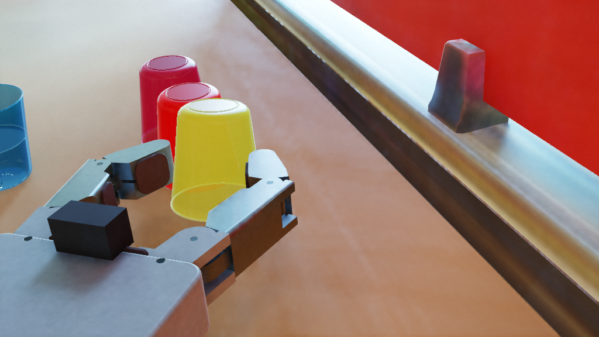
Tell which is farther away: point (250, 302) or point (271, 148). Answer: point (271, 148)
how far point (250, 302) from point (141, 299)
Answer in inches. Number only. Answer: 5.3
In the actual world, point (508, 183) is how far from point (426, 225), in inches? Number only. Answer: 3.2
